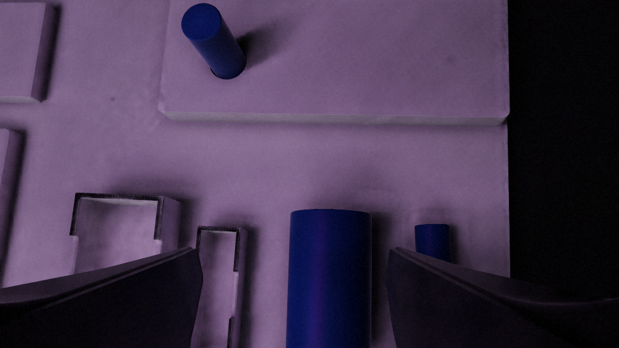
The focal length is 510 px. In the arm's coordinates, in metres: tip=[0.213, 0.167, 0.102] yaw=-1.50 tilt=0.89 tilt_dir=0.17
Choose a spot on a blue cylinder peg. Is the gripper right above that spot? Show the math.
Blue cylinder peg: pixel (213, 37)
Where the gripper would land: (319, 266)
Gap right in the image ≈ -0.038 m
Gap up in the image ≈ 0.083 m
Image right, in the arm's axes = (cos(yaw), sin(yaw)) = (cos(-1.50), sin(-1.50)) = (0.071, -0.997)
Image up, in the arm's axes = (-sin(yaw), cos(yaw)) = (0.997, 0.071)
Move = gap right · image right + gap up · image up = -0.038 · (0.071, -0.997) + 0.083 · (0.997, 0.071) = (0.080, 0.044) m
New position = tip + move = (0.213, 0.167) + (0.080, 0.044) = (0.293, 0.211) m
Distance to move = √(0.080² + 0.044²) = 0.091 m
Lined up (within 0.02 m)? 0.091 ≥ 0.02, so no
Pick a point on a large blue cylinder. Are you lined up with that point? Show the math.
Large blue cylinder: pixel (327, 319)
Where the gripper would land: (319, 266)
Gap right in the image ≈ 0.003 m
Gap up in the image ≈ -0.019 m
Image right, in the arm's axes = (cos(yaw), sin(yaw)) = (cos(-1.50), sin(-1.50)) = (0.071, -0.997)
Image up, in the arm's axes = (-sin(yaw), cos(yaw)) = (0.997, 0.071)
Move = gap right · image right + gap up · image up = 0.003 · (0.071, -0.997) + (-0.019) · (0.997, 0.071) = (-0.019, -0.004) m
New position = tip + move = (0.213, 0.167) + (-0.019, -0.004) = (0.194, 0.163) m
Distance to move = √((-0.019)² + (-0.004)²) = 0.019 m
Lined up (within 0.02 m)? 0.019 < 0.02, so yes
